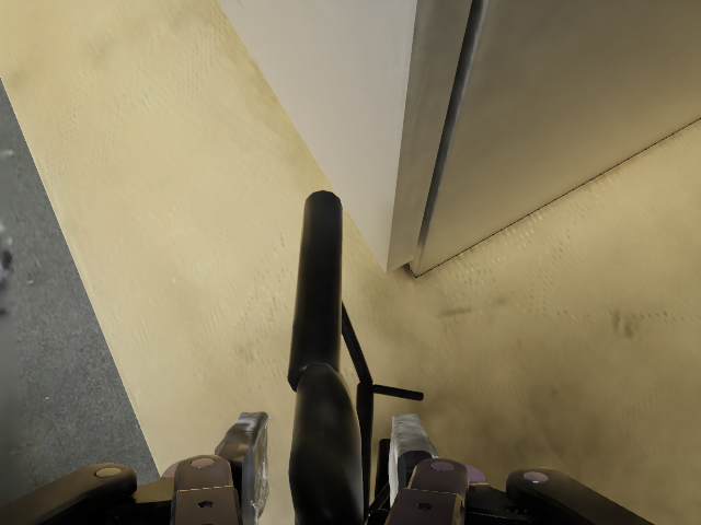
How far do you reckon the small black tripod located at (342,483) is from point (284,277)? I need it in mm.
281 millimeters.
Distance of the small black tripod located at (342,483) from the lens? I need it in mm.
151 millimeters.
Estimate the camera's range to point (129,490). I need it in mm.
136 millimeters.
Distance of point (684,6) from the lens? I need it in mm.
263 millimeters.
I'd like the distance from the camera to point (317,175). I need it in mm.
449 millimeters.
